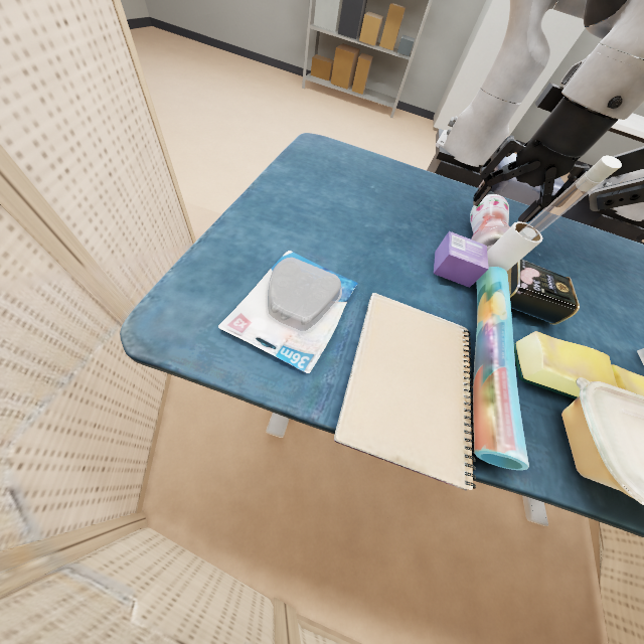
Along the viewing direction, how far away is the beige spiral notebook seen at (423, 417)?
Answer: 27.2 centimetres
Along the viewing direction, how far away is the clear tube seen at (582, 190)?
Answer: 28.1 centimetres
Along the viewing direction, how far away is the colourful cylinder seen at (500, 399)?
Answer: 26.7 centimetres
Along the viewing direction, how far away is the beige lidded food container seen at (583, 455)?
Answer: 27.3 centimetres
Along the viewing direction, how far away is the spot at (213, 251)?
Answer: 36.4 centimetres
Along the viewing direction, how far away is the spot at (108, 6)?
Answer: 50.6 centimetres
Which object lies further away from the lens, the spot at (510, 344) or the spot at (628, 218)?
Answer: The spot at (628, 218)
